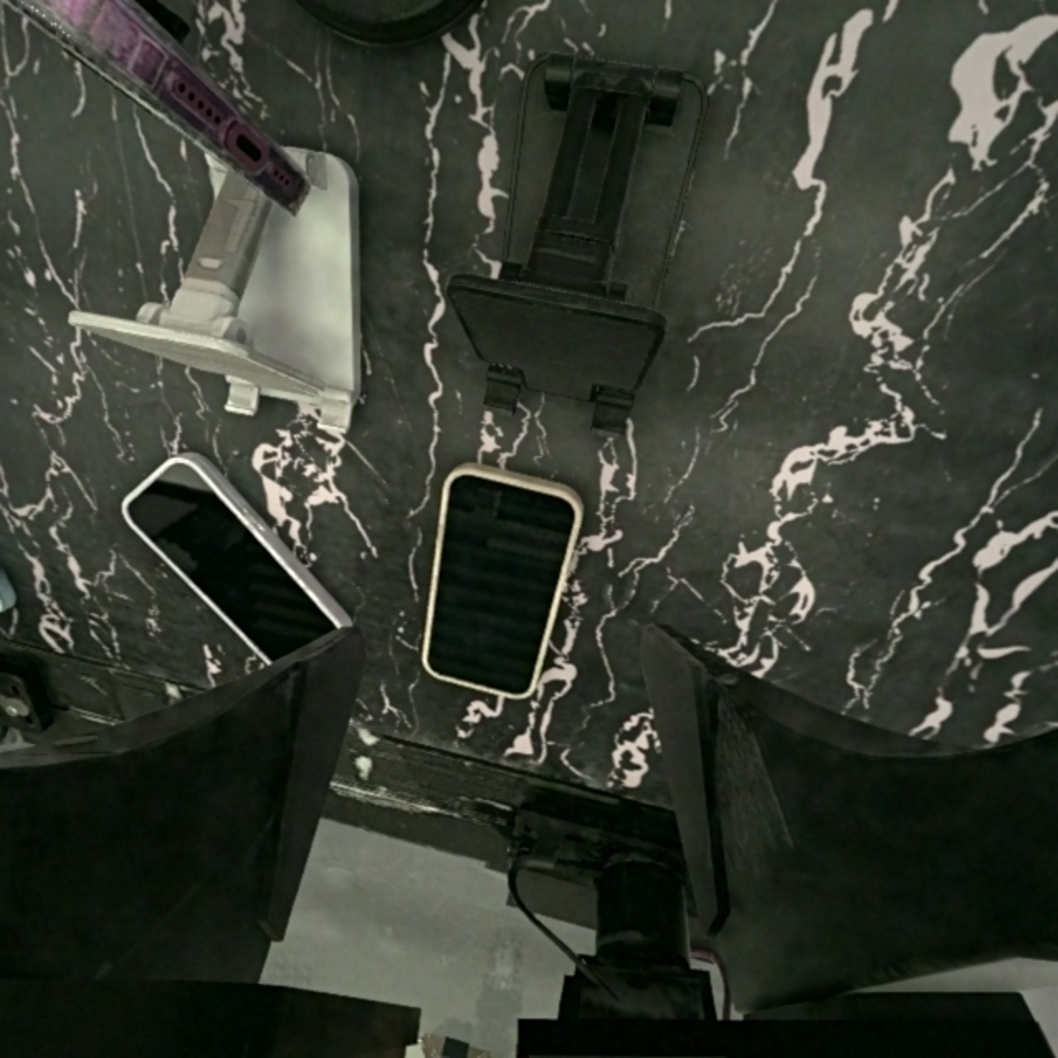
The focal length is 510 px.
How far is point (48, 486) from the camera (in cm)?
33.9
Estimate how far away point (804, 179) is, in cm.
20.4
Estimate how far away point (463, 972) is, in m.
0.543
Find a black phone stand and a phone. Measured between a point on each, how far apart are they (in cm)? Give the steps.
Black phone stand: at (615, 200), depth ≈ 16.9 cm
Phone: at (536, 519), depth ≈ 27.7 cm
Difference across the image ≈ 10.6 cm
Depth difference = 27.7 - 16.9 = 10.8 cm
Distance = √(difference across the image² + depth difference²) = √(10.6² + 10.8²) = 15.1 cm
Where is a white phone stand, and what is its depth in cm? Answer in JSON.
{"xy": [258, 268], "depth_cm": 24.4}
